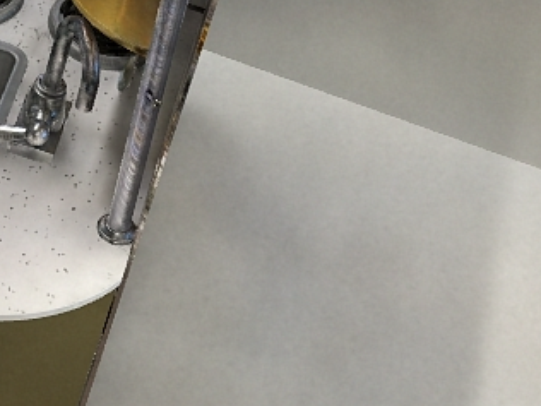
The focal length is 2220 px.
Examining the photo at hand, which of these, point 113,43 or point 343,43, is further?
point 343,43

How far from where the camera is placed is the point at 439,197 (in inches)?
134.10

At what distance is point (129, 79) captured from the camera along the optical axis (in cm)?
244.4

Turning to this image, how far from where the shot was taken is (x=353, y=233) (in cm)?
330.2

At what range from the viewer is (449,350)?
125.54 inches

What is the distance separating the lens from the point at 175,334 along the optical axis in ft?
10.078

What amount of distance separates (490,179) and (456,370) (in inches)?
16.43

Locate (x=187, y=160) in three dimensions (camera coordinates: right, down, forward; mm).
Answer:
(-124, -64, 3318)

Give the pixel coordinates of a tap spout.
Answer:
(72, 29)

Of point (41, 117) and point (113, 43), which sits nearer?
point (41, 117)

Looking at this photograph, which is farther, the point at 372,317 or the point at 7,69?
the point at 372,317

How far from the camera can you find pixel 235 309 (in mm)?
3135

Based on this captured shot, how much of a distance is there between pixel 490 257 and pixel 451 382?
273mm

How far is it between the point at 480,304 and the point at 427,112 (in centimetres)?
40.1

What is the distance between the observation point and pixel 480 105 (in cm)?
358.4

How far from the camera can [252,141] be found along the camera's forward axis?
3.384 metres

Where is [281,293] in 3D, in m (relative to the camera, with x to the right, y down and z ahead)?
(0.016, 0.130, 3.179)

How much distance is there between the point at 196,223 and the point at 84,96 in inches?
36.62
